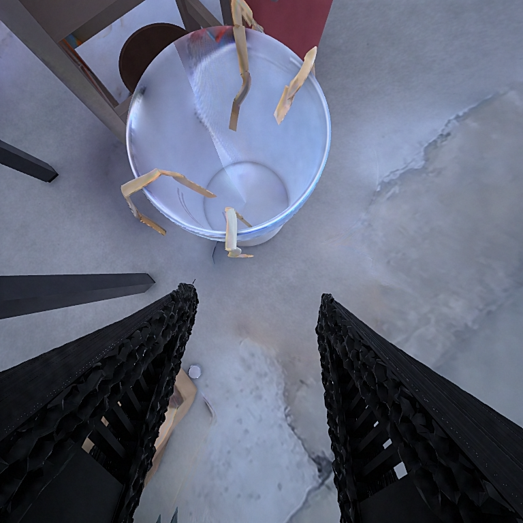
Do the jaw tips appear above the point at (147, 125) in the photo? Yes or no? No.
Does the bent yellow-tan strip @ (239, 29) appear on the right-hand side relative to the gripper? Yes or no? No.
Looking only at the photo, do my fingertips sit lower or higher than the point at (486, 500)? Higher.
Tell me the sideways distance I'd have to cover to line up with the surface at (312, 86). 7cm right.
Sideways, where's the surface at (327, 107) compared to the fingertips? 9cm right.
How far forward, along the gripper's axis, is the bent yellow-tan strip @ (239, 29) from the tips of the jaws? 36cm.
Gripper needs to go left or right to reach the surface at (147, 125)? Left.
